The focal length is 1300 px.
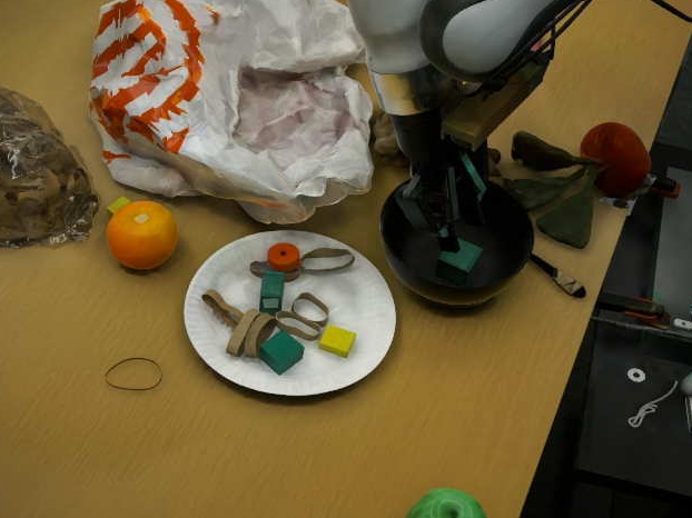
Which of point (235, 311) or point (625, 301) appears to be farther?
point (625, 301)

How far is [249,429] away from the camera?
130.6 cm

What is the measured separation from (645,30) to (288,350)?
2.453 feet

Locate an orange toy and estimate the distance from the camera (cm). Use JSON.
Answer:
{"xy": [156, 235], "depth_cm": 138.9}

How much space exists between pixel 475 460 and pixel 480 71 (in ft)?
1.314

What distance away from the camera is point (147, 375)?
1.339 m

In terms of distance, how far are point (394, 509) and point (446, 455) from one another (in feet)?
0.276

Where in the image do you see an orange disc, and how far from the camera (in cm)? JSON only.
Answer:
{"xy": [286, 261], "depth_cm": 141.5}

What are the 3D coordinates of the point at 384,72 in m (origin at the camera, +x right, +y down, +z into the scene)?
(0.037, -0.181, 1.260)

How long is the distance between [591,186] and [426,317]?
27.3 centimetres

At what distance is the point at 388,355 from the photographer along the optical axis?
1379 mm

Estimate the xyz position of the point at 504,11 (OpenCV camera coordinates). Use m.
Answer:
(0.137, -0.213, 1.116)

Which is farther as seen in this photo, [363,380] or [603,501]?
[603,501]

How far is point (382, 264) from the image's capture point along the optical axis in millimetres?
1460

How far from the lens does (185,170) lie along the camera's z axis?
1.451 meters

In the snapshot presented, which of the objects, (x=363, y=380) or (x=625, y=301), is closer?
(x=363, y=380)

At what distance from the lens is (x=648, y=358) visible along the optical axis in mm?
1546

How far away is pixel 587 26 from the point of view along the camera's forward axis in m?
1.761

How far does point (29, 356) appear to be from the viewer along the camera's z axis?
1.343 meters

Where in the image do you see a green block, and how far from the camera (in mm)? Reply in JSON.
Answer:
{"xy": [280, 348], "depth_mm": 1347}
